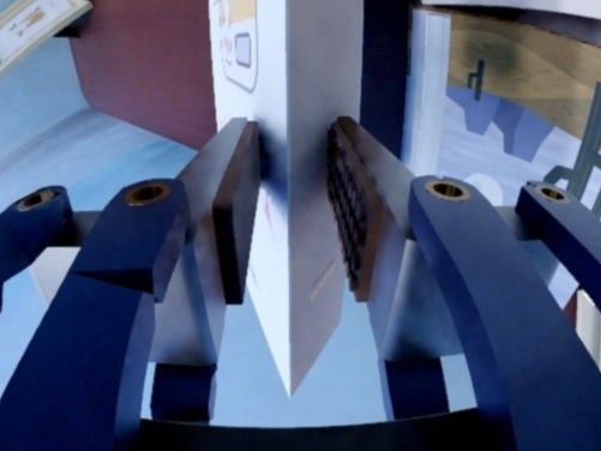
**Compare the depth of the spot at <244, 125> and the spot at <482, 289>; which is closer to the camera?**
The spot at <482, 289>.

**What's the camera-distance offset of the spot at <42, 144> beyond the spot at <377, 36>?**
~288 millimetres.

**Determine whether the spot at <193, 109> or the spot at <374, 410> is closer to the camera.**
The spot at <374, 410>.

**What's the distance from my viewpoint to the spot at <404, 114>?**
~247 millimetres.

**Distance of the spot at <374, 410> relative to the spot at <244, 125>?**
~208 millimetres.

